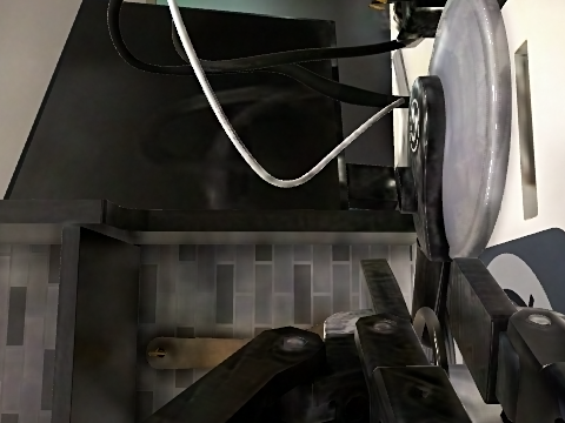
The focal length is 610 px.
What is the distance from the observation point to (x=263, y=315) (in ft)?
1.447

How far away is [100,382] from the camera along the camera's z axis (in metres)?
0.362

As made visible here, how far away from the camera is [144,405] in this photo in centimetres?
43.5

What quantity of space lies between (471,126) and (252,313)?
24.5cm

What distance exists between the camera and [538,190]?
0.670 feet

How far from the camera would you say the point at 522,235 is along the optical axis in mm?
220

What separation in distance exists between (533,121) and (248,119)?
22.92 inches

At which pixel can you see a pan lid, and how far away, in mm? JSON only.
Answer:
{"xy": [453, 102], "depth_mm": 261}

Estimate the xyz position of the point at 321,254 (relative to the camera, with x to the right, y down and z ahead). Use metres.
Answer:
(0.029, 0.032, 0.446)

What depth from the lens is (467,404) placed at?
0.521 feet

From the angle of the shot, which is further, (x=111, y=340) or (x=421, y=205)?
(x=111, y=340)

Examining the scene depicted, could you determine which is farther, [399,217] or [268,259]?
[268,259]

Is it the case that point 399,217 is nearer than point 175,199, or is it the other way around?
point 399,217

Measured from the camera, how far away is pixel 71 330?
1.055 ft

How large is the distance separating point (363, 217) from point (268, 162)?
370 mm

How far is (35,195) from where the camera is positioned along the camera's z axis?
2.173ft

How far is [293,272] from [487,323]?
1.035ft

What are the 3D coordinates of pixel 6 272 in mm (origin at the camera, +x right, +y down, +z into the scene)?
(-205, 45, 453)
